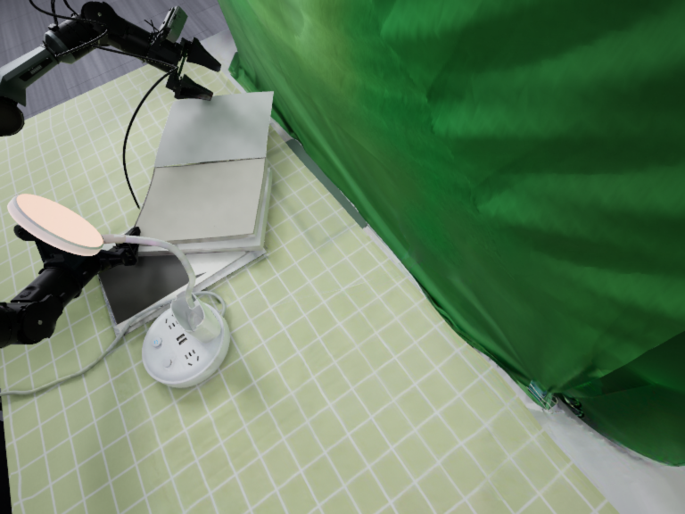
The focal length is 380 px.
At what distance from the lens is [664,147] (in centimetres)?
20.4

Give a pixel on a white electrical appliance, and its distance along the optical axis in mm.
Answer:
(191, 328), 606 mm

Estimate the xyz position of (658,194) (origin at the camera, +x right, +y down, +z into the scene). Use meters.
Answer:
(0.176, -0.035, 0.214)

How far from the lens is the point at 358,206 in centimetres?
72.0

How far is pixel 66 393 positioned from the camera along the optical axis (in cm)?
61.6

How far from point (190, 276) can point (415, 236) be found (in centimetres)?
32.8

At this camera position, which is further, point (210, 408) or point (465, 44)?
point (210, 408)

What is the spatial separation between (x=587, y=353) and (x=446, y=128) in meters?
0.24

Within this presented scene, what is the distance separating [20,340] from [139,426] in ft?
0.65

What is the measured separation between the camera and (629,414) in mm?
424

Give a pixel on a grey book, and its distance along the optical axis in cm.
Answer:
(222, 274), 68.8 cm

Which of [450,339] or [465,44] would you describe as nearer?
[465,44]

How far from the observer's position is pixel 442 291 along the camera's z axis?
0.59 metres

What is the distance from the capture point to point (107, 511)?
52.1cm

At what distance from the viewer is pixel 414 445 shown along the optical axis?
512mm

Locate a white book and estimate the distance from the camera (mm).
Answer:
(204, 218), 713 mm

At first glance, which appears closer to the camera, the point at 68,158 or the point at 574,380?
the point at 574,380

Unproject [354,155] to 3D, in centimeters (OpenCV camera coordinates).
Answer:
(2.0, -16.8, 63.6)

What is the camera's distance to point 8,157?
0.96m

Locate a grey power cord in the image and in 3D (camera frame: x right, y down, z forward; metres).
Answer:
[75,375], at (-0.434, 0.192, 0.624)

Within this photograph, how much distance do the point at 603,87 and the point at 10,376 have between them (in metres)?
0.88
